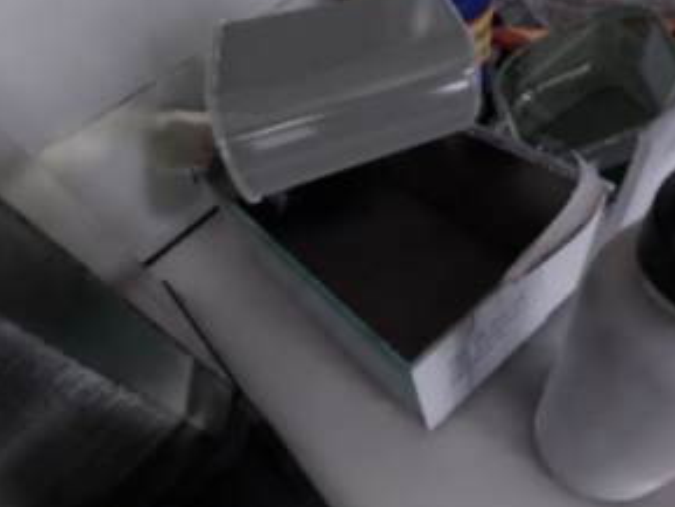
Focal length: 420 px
**Question:** For my lab report, what is the width of the clear plastic tub located at (288, 71) (mm)? Return JSON.
**Answer:** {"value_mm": 194}

**Question:** depth check: the white water bottle located at (638, 412) vs the clear plastic tub located at (288, 71), which is farther
Return JSON.
**Answer:** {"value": "clear plastic tub"}

